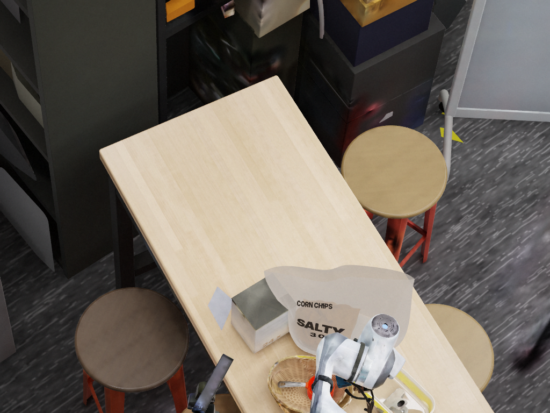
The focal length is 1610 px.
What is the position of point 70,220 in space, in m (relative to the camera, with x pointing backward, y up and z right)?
(-5.286, -0.045, -0.670)

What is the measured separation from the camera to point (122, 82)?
4.85 metres

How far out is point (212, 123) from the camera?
4.79m

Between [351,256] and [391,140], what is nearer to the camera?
[351,256]

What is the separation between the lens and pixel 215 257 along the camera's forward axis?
4.57m

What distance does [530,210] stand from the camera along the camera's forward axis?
582.7 cm

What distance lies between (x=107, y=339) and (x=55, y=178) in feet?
1.85

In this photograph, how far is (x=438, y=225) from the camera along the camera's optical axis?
18.957 feet

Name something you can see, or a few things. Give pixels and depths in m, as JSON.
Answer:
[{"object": "box", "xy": [265, 328], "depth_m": 4.333}, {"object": "large red measuring cup", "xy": [309, 384], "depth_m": 4.358}, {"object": "stool", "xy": [142, 320], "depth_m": 4.819}]

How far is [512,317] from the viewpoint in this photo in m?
5.61

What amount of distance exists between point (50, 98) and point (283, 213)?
751 millimetres

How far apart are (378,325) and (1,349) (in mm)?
1843

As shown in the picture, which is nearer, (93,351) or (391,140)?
(93,351)

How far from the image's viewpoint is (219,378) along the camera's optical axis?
4021mm

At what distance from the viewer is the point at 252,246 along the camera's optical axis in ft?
15.08

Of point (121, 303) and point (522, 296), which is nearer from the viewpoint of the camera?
point (121, 303)

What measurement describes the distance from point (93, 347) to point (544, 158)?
6.609ft

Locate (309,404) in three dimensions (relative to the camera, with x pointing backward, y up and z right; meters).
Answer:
(-4.352, -0.533, 0.093)
